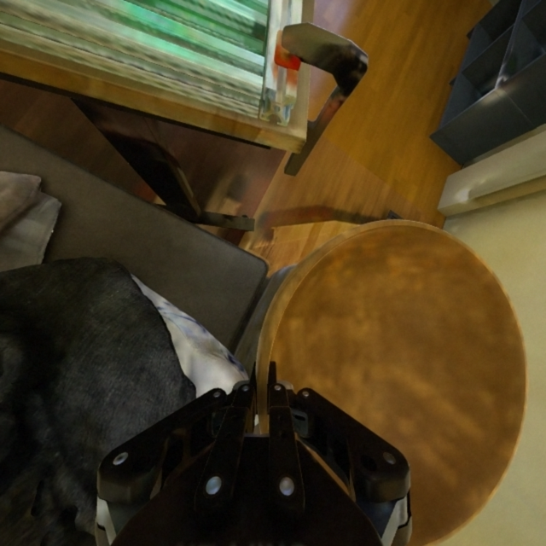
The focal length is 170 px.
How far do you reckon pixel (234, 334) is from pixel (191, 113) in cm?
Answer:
47.2 centimeters
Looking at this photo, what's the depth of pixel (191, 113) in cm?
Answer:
20.8 centimeters
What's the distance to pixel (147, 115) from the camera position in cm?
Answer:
25.7 centimeters
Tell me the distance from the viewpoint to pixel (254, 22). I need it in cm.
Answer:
18.5 centimeters
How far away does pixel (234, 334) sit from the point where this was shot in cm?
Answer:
48.4 centimeters
